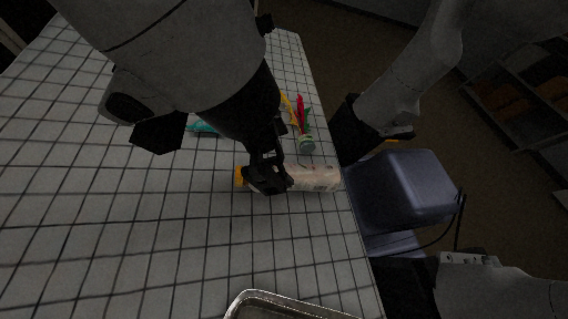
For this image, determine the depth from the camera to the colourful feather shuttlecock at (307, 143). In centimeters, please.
approximately 39.5 cm
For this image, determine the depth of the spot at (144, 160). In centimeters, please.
approximately 32.5 cm
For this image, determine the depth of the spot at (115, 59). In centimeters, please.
approximately 8.3 cm
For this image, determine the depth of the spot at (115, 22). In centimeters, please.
approximately 6.7 cm
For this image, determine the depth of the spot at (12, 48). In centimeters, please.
approximately 58.5 cm
